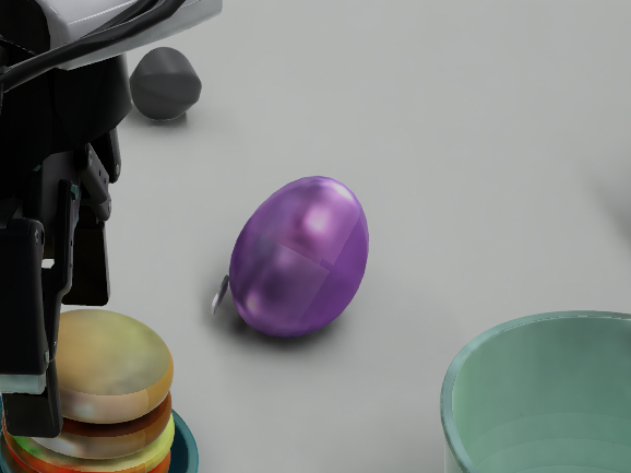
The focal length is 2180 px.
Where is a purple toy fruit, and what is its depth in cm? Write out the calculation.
Pixel: (274, 272)
Opposite edges: (269, 335), (331, 178)
Span in the image = √((331 − 269)² + (335 − 178)²) = 169 px
Physical span ≈ 7.7 cm
Distance from the camera = focal length × physical span ÷ span in the image = 2180 × 7.7 ÷ 169 = 99.3 cm
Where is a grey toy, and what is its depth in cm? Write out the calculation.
Pixel: (167, 70)
Opposite edges: (138, 110), (188, 60)
Span in the image = √((188 − 138)² + (110 − 60)²) = 71 px
Physical span ≈ 3.7 cm
Distance from the camera = focal length × physical span ÷ span in the image = 2180 × 3.7 ÷ 71 = 113.6 cm
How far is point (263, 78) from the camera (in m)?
1.198
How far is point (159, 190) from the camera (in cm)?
109.3
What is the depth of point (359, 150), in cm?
114.7
